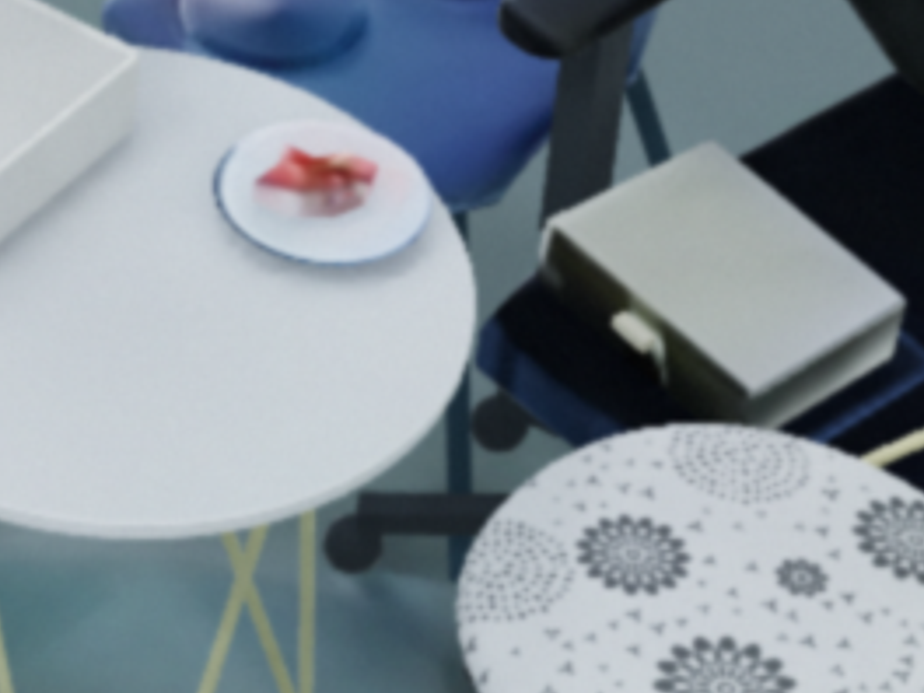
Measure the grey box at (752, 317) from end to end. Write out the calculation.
Physical span: about 24.9 cm
Edges: (602, 192), (839, 390)
Span in the image = sqrt((839 - 602)^2 + (390 - 192)^2) = 309 px
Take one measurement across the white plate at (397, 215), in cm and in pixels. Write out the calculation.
Physical span: about 15.8 cm
Edges: (214, 192), (430, 192)
Span in the image = 430 - 214 = 216 px
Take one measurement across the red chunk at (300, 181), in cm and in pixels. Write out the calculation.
Physical span: about 8.1 cm
Edges: (259, 177), (370, 190)
Span in the image = sqrt((370 - 259)^2 + (190 - 177)^2) = 112 px
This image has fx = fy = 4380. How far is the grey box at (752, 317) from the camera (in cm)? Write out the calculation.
Distance = focal length * physical span / span in the image = 4380 * 24.9 / 309 = 353.0 cm
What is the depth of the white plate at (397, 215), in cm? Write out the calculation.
Distance = focal length * physical span / span in the image = 4380 * 15.8 / 216 = 320.4 cm
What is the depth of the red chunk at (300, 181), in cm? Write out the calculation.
Distance = focal length * physical span / span in the image = 4380 * 8.1 / 112 = 316.8 cm
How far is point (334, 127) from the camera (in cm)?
322.5
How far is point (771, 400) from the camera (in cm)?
338.0
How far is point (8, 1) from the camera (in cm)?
321.2
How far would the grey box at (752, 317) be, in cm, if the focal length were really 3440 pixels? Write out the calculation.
Distance = focal length * physical span / span in the image = 3440 * 24.9 / 309 = 277.2 cm
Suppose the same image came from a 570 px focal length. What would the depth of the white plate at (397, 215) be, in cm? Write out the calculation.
Distance = focal length * physical span / span in the image = 570 * 15.8 / 216 = 41.7 cm
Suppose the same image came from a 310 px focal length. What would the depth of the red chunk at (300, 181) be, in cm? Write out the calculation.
Distance = focal length * physical span / span in the image = 310 * 8.1 / 112 = 22.4 cm
